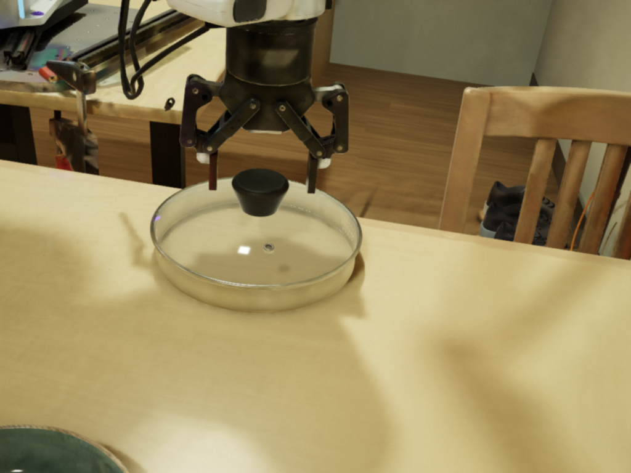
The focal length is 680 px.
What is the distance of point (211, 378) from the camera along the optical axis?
535 millimetres

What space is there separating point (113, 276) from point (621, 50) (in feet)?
6.50

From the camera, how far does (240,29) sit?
0.54m

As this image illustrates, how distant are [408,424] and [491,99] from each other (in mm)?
508

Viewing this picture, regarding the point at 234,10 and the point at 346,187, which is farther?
the point at 346,187

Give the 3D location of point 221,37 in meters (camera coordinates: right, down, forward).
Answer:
(-0.155, -0.329, 1.127)

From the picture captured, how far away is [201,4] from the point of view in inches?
19.25

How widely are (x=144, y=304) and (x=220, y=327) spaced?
0.07 m

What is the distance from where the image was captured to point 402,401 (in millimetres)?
531

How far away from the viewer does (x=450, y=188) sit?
916 mm

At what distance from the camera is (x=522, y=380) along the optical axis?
0.56 metres

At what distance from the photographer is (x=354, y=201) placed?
238.8 cm

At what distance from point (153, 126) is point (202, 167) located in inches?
19.91

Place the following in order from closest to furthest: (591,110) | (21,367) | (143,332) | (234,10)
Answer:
1. (234,10)
2. (21,367)
3. (143,332)
4. (591,110)

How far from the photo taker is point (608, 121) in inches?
34.90

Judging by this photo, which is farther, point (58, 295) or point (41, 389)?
point (58, 295)

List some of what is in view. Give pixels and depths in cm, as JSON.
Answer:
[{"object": "glass lid", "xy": [203, 237], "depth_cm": 62.5}, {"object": "chair", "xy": [541, 114], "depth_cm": 88.8}]

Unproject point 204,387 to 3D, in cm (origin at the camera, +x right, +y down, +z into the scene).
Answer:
(-8.6, 11.6, 52.6)
